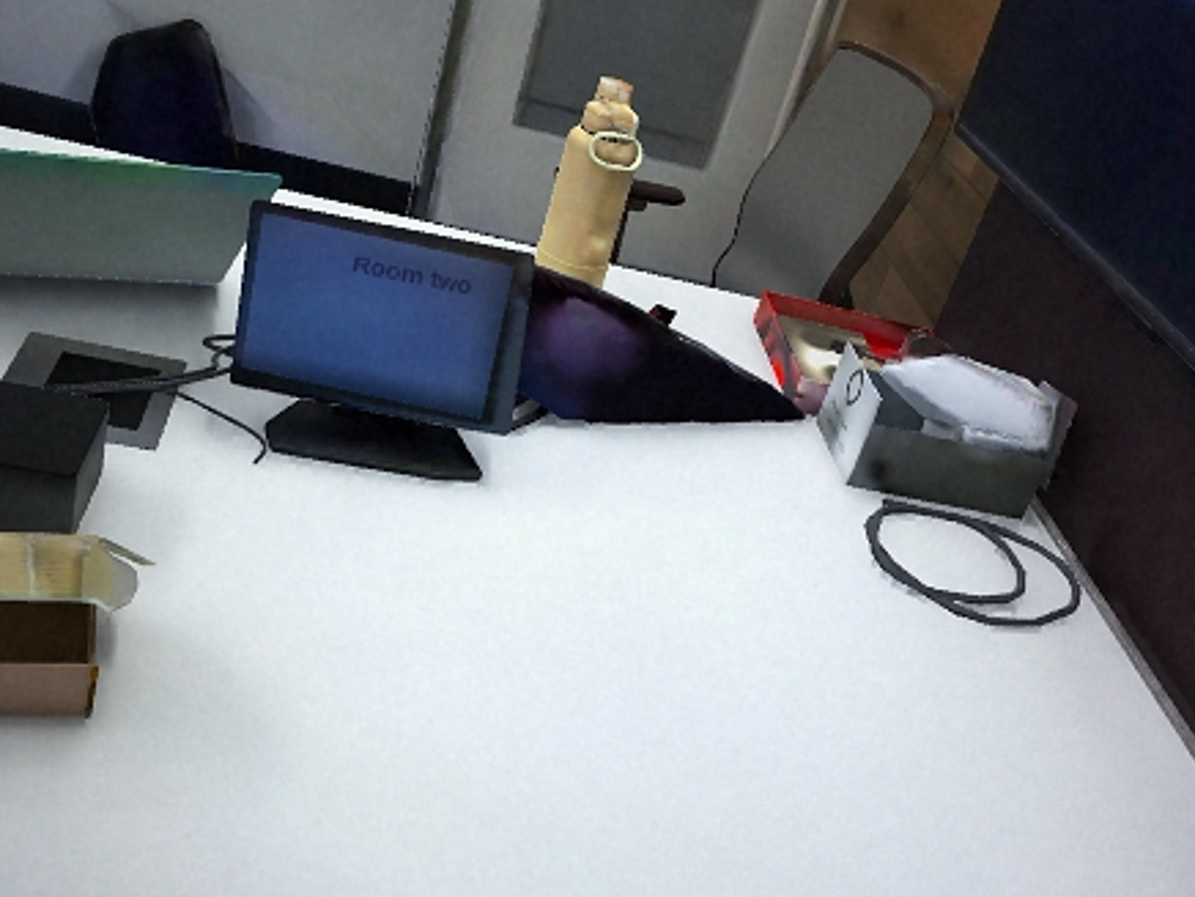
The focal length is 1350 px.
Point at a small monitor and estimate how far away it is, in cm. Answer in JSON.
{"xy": [313, 314], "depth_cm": 118.1}
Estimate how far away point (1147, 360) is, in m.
1.394
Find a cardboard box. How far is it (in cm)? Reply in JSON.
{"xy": [34, 613], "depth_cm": 92.6}
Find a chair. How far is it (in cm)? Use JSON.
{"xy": [837, 292], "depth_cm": 204.1}
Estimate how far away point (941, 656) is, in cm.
121.6
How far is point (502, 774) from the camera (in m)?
0.927
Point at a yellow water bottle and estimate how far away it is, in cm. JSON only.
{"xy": [596, 171], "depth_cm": 158.9}
